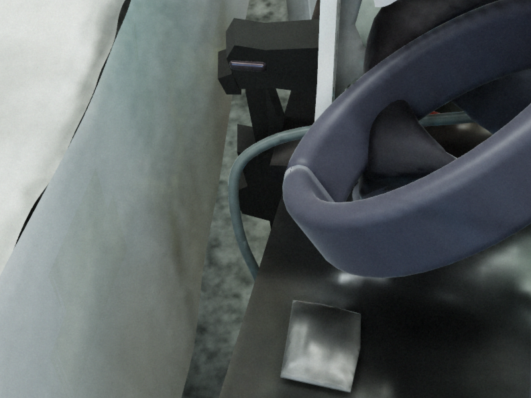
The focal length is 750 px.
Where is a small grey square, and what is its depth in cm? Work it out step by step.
Position in the image: (330, 344)
Endpoints: (286, 338), (359, 353)
Apparent size = √((359 - 286)² + (353 - 338)²) = 75 px
Actual size ≈ 3.2 cm
Depth = focal length × actual size / apparent size = 750 × 3.2 / 75 = 32.0 cm
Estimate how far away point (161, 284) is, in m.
0.507
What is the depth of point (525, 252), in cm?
34.7
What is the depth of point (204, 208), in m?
0.595
